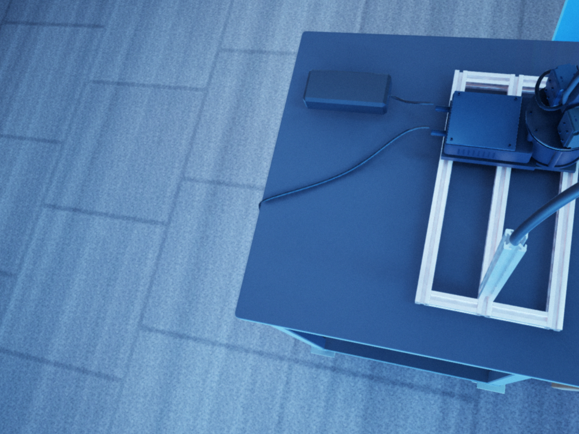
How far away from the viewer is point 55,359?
68.00 inches

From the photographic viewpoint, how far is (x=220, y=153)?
1825mm

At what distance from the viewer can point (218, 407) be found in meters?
1.561

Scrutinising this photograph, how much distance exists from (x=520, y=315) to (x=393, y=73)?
0.442 meters

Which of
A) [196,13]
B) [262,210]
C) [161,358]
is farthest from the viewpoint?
[196,13]

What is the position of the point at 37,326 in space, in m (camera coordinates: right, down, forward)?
(-0.817, 0.355, 1.779)

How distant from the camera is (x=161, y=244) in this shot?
5.803 feet

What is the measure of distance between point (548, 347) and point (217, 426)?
3.478 feet

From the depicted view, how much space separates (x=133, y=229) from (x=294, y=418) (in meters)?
0.798

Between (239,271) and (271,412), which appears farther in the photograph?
(239,271)

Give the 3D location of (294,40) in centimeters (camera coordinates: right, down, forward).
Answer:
(1.9, -61.2, 189.9)

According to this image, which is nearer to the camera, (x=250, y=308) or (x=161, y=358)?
(x=250, y=308)

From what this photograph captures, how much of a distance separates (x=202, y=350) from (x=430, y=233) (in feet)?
3.326

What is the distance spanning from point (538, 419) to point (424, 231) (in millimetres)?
834

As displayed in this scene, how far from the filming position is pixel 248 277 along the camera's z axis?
87.4 cm

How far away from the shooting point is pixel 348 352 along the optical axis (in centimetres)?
138.1

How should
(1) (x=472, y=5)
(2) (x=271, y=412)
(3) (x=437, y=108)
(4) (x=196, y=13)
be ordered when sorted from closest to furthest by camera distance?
(3) (x=437, y=108) < (2) (x=271, y=412) < (1) (x=472, y=5) < (4) (x=196, y=13)

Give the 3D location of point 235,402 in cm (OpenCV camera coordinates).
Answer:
(-15.2, 52.7, 155.5)

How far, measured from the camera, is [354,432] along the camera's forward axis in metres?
1.457

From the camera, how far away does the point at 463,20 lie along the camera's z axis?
1.771 m

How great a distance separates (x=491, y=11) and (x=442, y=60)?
1012mm

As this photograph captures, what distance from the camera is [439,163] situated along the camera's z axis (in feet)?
2.742

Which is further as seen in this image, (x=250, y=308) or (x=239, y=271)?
(x=239, y=271)
